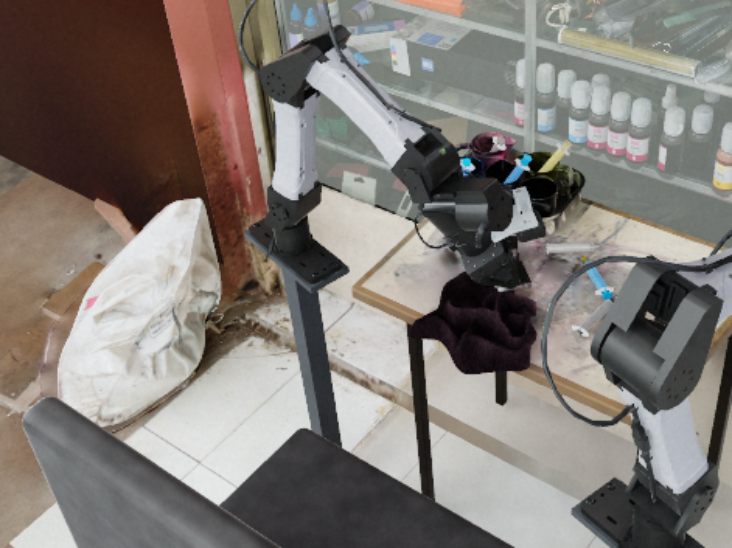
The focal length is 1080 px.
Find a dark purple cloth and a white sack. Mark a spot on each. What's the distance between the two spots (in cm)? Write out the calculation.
Dark purple cloth: pixel (462, 319), depth ≈ 167.9 cm
White sack: pixel (156, 342), depth ≈ 244.2 cm
Difference in the image plane ≈ 57.7 cm
Depth difference = 244.2 - 167.9 = 76.3 cm
Straight-line distance = √(difference in the image plane² + depth difference²) = √(57.7² + 76.3²) = 95.7 cm
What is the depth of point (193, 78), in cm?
237.5
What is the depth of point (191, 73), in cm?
236.8
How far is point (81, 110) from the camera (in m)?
3.000
